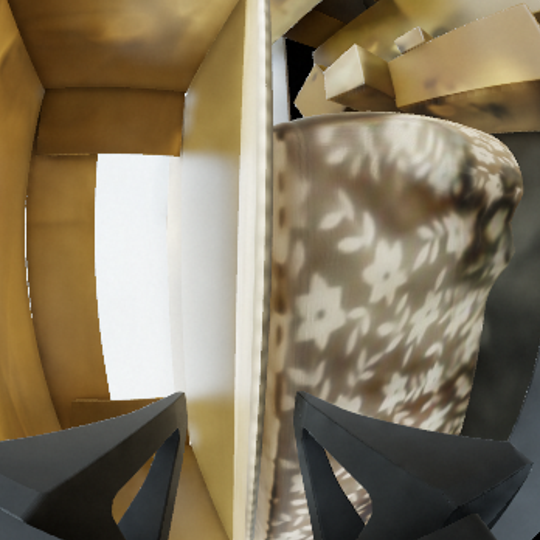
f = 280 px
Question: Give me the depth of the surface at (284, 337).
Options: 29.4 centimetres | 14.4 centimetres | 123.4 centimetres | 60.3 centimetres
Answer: 14.4 centimetres

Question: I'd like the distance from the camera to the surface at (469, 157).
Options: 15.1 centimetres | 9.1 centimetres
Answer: 15.1 centimetres

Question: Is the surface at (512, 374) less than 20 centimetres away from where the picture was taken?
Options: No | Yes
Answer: No

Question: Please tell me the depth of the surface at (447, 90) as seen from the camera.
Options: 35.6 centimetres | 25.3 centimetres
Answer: 25.3 centimetres

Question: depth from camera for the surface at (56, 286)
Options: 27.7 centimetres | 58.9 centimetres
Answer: 27.7 centimetres

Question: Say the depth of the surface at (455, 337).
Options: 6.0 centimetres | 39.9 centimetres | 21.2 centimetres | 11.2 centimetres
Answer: 21.2 centimetres

